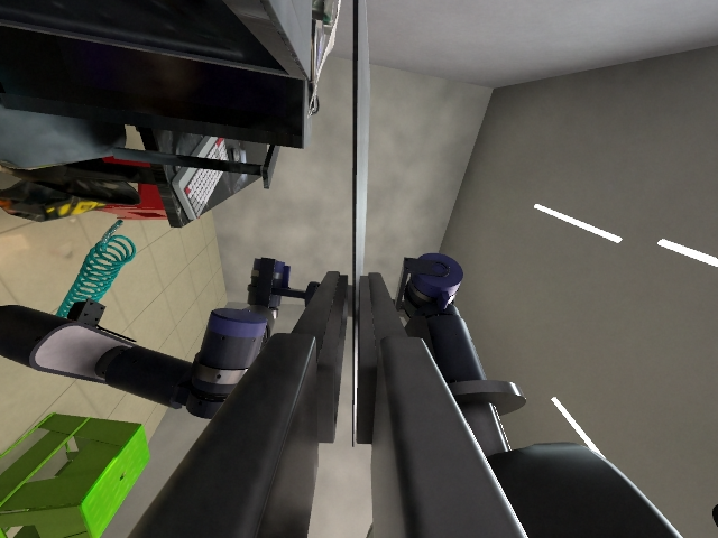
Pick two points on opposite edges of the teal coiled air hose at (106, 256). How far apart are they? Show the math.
Actual size ~ 8.0 cm
Endpoints: (94, 246), (120, 268)
Apparent size = sqrt((120 - 94)**2 + (268 - 246)**2) = 34 px
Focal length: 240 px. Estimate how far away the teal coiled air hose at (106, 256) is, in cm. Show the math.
Depth = focal length * actual size / apparent size = 240 * 8.0 / 34 = 56.5 cm
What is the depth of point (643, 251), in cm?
120.4
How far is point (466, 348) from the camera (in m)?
0.399
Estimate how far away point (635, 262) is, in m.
1.232
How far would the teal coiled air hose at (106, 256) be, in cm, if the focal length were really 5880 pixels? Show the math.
Depth = focal length * actual size / apparent size = 5880 * 8.0 / 34 = 1383.5 cm
